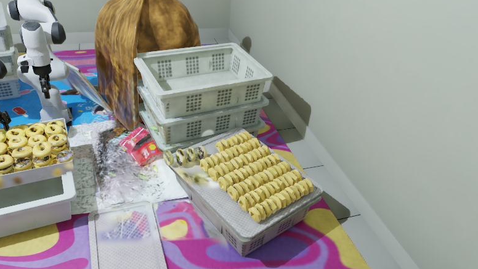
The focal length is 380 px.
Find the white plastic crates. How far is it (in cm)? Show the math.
Position in the image: (180, 73)
Endpoints: (145, 86), (270, 72)
Size in the image = √((270 - 145)² + (86 - 72)²) = 126 px
Actual size ≈ 67.7 cm
Depth = focal length · actual size / size in the image = 380 · 67.7 / 126 = 204.2 cm
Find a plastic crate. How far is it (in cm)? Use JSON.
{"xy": [234, 119], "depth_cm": 210.4}
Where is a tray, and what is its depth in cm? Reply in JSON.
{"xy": [28, 174], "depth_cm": 165.9}
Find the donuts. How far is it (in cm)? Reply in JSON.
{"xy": [243, 181], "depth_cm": 169.5}
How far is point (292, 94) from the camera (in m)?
2.535
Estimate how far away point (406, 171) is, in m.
1.591
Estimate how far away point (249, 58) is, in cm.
218.7
